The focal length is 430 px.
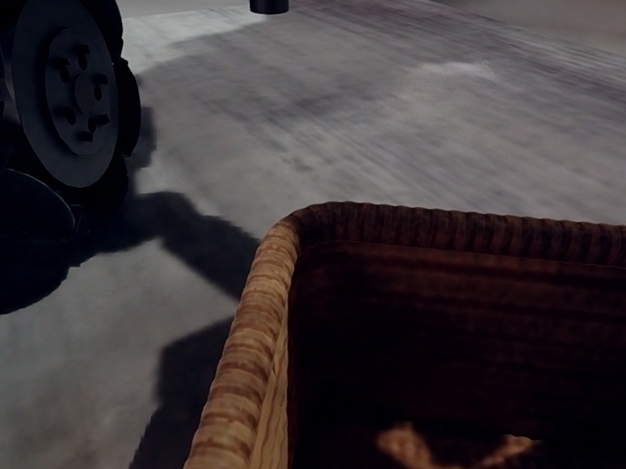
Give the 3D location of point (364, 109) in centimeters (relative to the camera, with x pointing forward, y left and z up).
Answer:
(51.3, -6.0, 14.7)

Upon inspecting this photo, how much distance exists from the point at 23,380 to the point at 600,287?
27.0 cm

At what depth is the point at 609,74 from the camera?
0.624 metres

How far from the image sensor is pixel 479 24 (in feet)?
2.718

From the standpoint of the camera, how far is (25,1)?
0.207m

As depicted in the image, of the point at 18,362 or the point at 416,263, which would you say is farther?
the point at 18,362

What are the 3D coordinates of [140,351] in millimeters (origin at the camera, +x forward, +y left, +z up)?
(244, 98, -66)

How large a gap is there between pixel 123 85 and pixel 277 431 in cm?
27.5

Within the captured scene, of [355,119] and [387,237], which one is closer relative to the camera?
[387,237]

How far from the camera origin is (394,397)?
0.660 feet

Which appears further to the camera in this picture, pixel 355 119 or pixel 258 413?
pixel 355 119

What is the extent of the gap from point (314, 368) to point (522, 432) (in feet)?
0.338

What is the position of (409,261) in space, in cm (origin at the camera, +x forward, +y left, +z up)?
(15.3, -3.4, -1.0)

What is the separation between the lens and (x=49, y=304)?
0.269 metres

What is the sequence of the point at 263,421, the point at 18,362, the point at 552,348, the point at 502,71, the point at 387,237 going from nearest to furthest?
the point at 263,421 → the point at 387,237 → the point at 552,348 → the point at 18,362 → the point at 502,71

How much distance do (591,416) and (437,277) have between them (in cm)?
10.4

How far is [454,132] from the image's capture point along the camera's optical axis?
18.53 inches

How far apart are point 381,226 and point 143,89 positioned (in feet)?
1.656

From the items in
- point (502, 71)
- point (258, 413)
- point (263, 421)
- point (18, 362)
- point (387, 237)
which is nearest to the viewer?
point (258, 413)

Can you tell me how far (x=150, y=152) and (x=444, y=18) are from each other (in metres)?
0.698

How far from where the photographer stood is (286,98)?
53.3cm

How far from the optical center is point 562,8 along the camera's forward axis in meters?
0.982

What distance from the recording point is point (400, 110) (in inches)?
20.14
